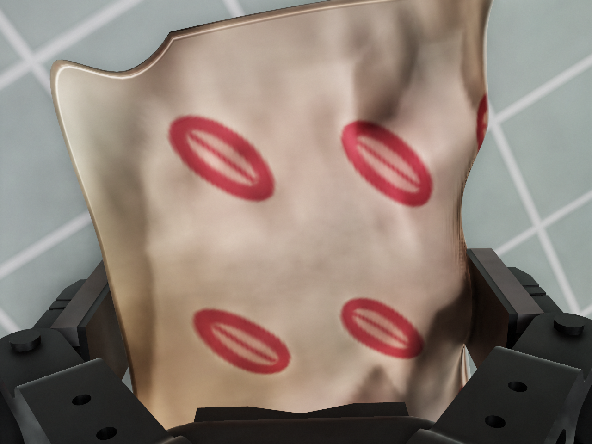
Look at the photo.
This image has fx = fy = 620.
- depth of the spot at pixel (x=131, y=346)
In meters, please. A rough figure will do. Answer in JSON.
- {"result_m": 0.13}
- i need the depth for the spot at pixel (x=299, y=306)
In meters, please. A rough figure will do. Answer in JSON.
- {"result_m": 0.13}
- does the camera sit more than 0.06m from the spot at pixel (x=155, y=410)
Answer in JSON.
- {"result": true}
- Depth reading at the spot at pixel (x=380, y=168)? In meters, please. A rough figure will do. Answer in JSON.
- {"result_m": 0.12}
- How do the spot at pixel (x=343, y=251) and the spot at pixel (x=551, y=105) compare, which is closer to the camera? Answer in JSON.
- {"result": "spot at pixel (x=343, y=251)"}
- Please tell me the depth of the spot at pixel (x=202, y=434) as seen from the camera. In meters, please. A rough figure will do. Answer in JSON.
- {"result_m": 0.09}
